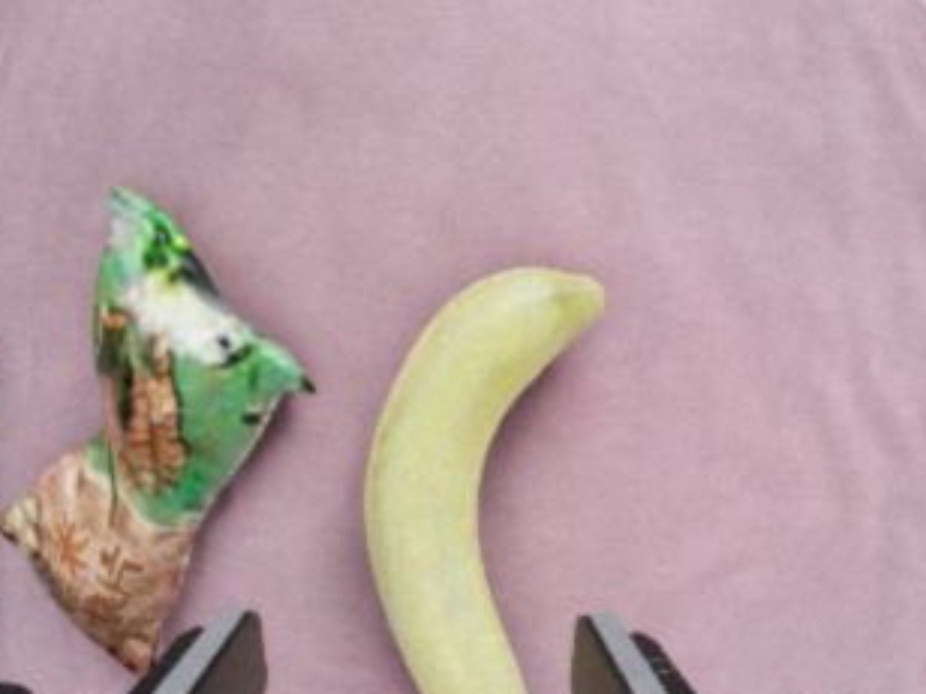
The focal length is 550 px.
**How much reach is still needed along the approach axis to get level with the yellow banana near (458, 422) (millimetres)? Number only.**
49

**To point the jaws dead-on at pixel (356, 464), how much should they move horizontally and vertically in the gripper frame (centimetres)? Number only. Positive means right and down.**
-2.4, -2.0

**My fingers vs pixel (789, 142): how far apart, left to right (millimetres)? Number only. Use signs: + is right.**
126

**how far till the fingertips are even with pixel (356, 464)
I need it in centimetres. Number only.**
9.0

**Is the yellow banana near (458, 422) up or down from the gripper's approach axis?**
up

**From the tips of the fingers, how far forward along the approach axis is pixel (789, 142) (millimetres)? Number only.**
57

